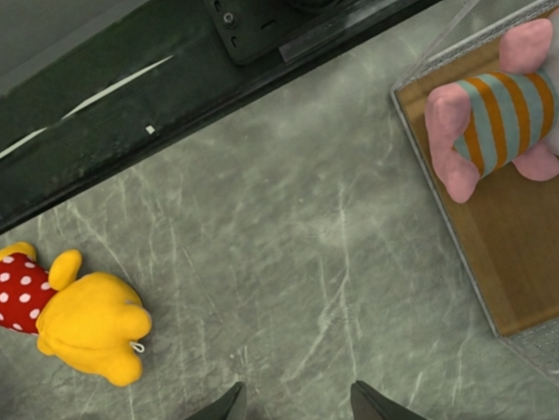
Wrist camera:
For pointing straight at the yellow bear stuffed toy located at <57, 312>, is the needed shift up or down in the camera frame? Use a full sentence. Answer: In image space, the end effector points at the yellow bear stuffed toy located at <57, 312> after moving up.
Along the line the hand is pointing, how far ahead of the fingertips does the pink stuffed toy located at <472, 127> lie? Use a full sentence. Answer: Depth-wise, along the approach, the pink stuffed toy located at <472, 127> lies in front of the fingers by 61 mm.
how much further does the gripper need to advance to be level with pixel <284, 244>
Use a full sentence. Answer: For the fingertips to be even with pixel <284, 244>, the arm must advance 180 mm.
